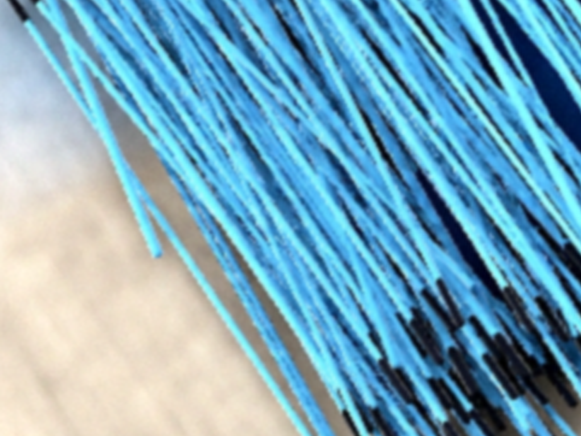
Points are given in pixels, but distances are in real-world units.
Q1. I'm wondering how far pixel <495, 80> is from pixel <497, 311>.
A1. Around 0.10 m.

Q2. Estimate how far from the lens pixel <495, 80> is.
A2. Pixel <495, 80> sits about 2.37 m away.

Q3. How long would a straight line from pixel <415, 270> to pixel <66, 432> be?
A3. roughly 0.15 m

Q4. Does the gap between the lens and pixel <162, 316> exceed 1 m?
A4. Yes.

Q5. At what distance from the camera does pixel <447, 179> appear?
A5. I'd say 2.34 m.

